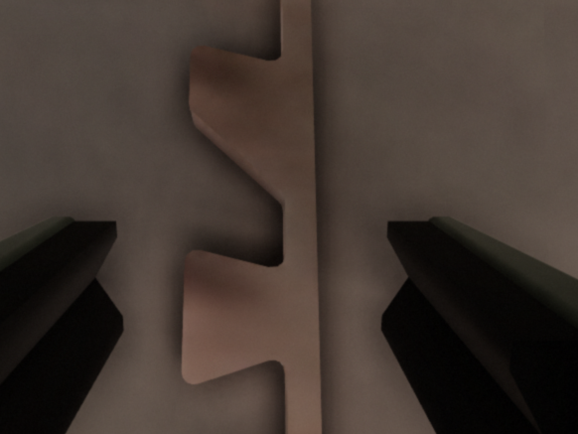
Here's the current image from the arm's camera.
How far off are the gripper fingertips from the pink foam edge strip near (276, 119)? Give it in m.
0.035 m
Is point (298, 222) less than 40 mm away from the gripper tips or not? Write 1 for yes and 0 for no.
1
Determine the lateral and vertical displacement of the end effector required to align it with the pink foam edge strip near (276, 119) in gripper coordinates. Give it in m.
right 0.005 m, then up 0.027 m
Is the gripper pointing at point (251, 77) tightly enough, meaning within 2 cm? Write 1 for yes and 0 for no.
0
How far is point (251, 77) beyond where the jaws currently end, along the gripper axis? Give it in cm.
2.6 cm
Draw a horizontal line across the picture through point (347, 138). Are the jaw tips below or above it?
below
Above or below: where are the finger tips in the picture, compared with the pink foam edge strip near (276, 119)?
below
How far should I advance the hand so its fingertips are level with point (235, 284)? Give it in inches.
0.2 in
